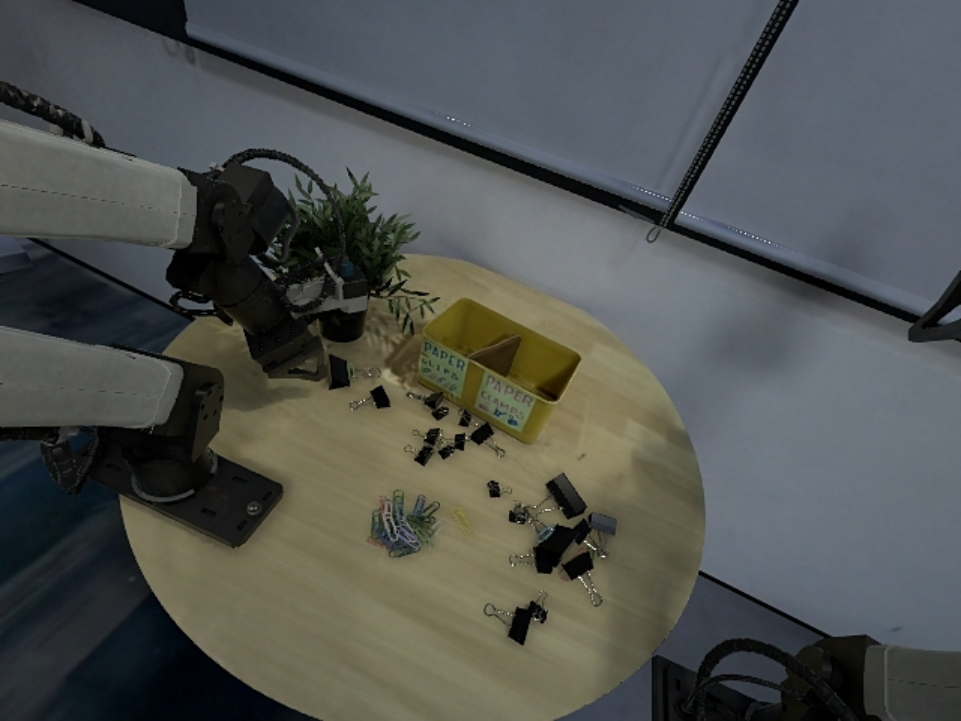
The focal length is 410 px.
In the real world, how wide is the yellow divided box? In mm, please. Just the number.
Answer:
156
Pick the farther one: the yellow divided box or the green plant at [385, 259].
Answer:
yellow divided box
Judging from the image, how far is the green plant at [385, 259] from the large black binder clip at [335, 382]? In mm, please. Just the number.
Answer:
187
